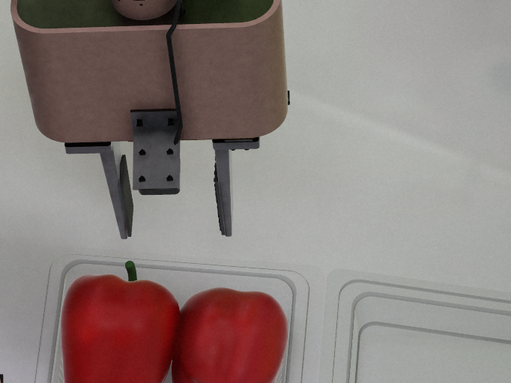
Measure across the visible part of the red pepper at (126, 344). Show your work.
Real size ≈ 7.3 cm
Edges: (60, 344), (176, 344)
Size in the image = 176 - 60 = 116 px
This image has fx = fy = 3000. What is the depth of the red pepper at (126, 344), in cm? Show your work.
Depth = focal length · real size / size in the image = 3000 · 7.3 / 116 = 188.8 cm
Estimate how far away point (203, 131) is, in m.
1.73
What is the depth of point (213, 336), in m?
1.89
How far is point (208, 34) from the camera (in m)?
1.67
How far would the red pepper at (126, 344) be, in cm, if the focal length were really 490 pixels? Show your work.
Depth = focal length · real size / size in the image = 490 · 7.3 / 116 = 30.8 cm
